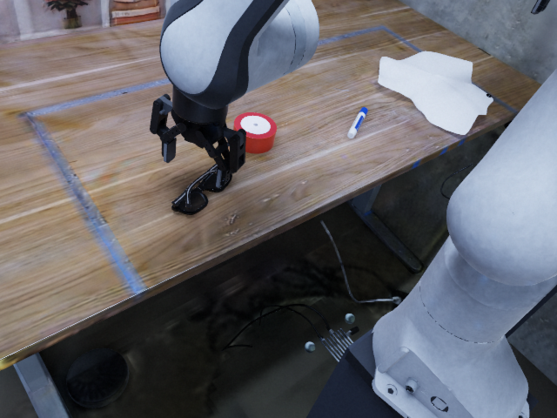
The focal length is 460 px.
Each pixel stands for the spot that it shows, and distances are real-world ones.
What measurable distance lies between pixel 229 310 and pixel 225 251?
37.94 inches

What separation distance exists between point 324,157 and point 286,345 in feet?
2.86

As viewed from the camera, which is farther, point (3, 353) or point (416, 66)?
point (416, 66)

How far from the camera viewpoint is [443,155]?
1695 millimetres

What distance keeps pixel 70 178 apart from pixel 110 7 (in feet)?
1.87

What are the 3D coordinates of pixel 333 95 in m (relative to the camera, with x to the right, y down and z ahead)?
(0.133, -0.274, 1.111)

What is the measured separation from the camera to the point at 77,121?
0.89 meters

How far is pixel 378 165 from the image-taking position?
37.50 inches

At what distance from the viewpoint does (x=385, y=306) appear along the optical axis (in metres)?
1.77

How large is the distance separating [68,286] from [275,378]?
100.8 cm

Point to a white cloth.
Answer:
[452,104]

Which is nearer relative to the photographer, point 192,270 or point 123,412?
point 192,270

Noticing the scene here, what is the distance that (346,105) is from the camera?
1089 mm

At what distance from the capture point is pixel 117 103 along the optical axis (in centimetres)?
95.0

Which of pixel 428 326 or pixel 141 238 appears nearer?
pixel 428 326

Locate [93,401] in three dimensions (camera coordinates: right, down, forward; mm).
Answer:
(-532, 555, 1328)

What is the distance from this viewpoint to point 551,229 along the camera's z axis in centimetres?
31.8

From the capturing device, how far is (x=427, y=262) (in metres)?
1.94
